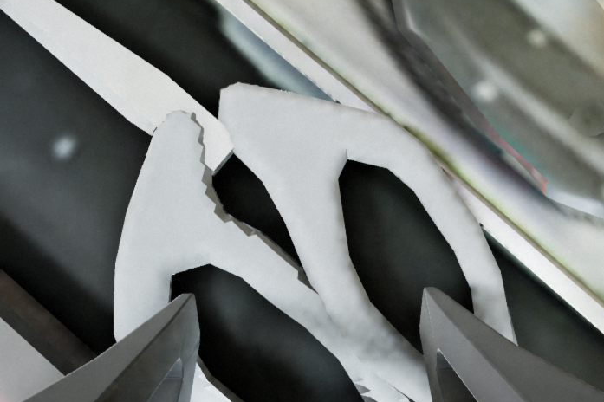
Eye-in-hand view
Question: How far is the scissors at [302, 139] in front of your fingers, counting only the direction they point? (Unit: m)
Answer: roughly 0.028 meters

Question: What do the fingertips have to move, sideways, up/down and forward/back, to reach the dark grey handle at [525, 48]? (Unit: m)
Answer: right by 0.070 meters, then up by 0.052 meters, then forward by 0.058 meters

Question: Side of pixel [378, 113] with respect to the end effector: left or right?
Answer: right

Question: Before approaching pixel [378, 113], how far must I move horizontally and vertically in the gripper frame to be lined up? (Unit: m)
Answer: right by 0.020 meters, then up by 0.039 meters

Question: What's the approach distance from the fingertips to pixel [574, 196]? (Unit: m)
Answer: roughly 0.031 meters

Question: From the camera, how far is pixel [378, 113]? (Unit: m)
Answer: roughly 0.131 meters

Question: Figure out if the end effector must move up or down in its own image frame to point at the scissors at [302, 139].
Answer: up

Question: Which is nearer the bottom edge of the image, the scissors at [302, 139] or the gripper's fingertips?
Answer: the gripper's fingertips

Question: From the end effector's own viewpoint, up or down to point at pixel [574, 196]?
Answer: up

